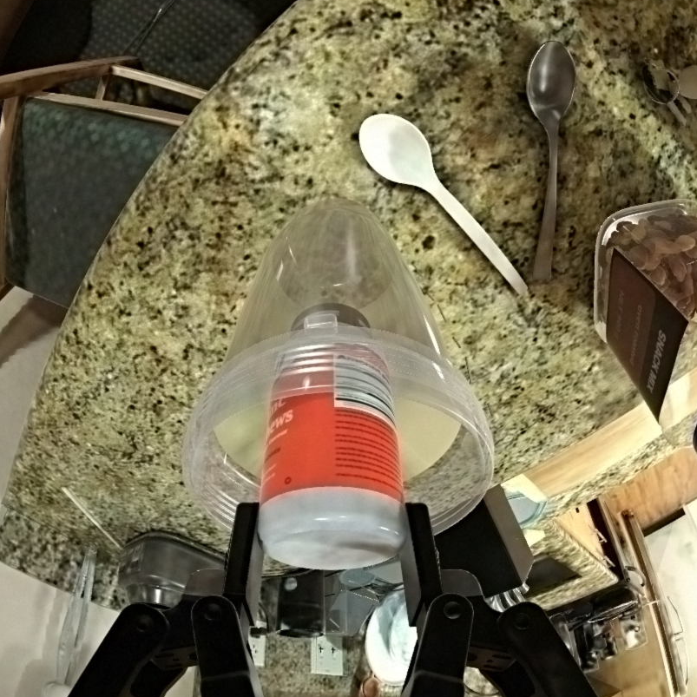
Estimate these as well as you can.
range to the clear plastic cup at (x=292, y=318)	0.120 meters
depth at the metal spoon at (x=547, y=94)	0.179 meters
lateral and vertical fingertip move to the clear plastic cup at (x=292, y=318)	Left 0.012 meters / up 0.065 meters
